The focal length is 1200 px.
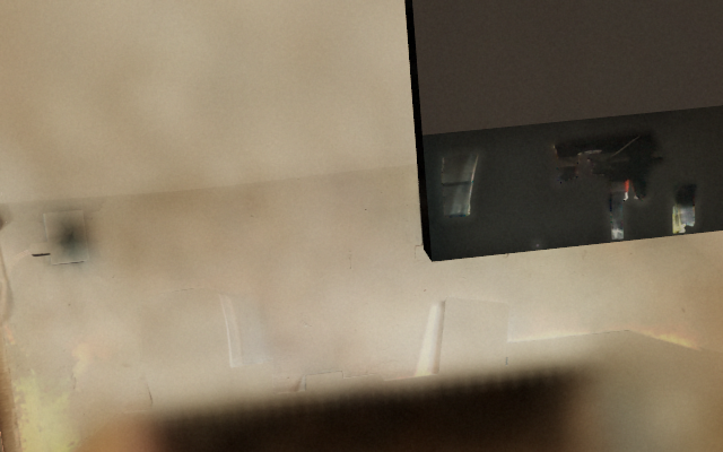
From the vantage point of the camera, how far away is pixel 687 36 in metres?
2.84

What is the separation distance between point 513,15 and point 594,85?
0.26 m

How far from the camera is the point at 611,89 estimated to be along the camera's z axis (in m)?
2.85

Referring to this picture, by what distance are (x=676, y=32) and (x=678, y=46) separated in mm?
35

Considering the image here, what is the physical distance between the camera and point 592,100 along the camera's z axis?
9.355ft

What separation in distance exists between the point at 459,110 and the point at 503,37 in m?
0.20

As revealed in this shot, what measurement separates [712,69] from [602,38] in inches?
11.11

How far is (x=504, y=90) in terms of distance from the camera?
2.83 metres

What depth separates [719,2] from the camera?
2833 mm

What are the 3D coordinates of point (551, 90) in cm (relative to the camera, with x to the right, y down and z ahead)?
(45.2, -32.0, 283.7)

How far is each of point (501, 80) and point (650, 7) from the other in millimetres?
392

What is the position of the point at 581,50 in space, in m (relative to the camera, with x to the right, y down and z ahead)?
(0.519, -0.415, 2.824)

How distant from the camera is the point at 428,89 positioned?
2.81m

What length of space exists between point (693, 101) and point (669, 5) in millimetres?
238

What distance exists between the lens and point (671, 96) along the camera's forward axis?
2869mm

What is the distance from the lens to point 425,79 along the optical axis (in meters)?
2.80

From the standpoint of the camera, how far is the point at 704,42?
2.85 meters

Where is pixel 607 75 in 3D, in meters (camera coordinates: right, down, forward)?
(0.584, -0.359, 2.842)
